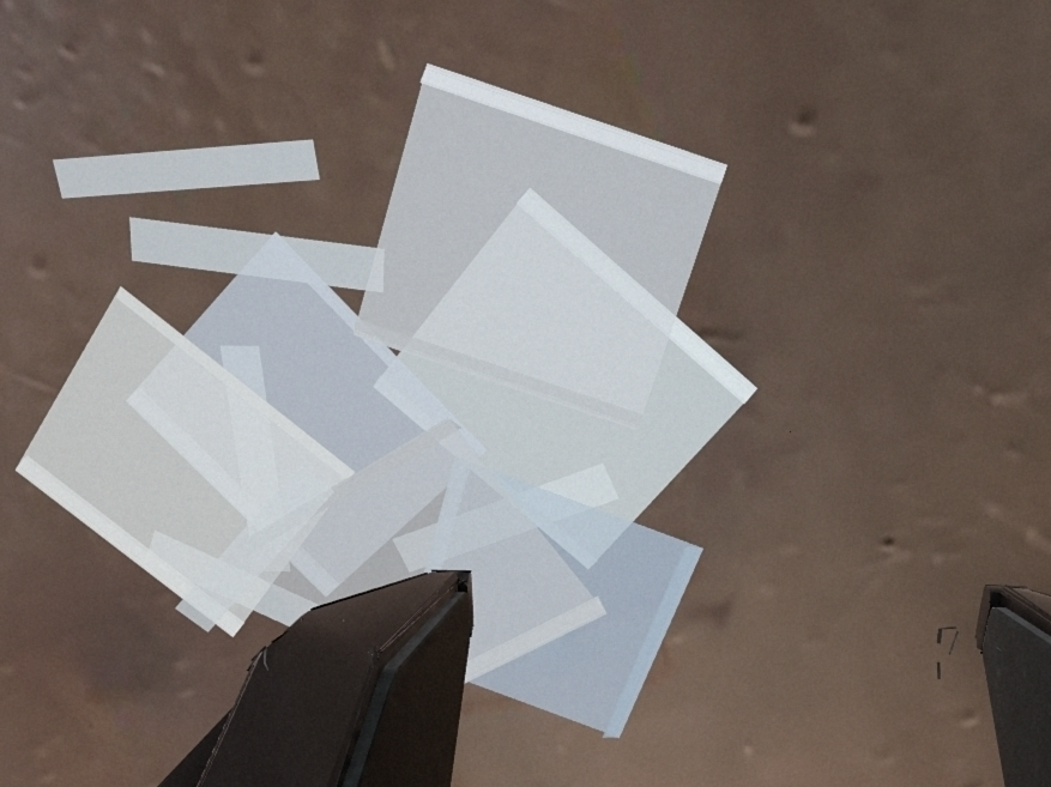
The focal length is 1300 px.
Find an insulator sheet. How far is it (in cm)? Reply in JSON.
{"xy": [494, 273], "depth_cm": 15.3}
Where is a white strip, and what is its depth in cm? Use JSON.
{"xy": [126, 173], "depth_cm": 15.7}
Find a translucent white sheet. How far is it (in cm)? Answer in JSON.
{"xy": [267, 542], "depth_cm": 16.1}
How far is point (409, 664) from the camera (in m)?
0.080
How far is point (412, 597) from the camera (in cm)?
9.5
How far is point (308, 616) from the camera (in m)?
0.086
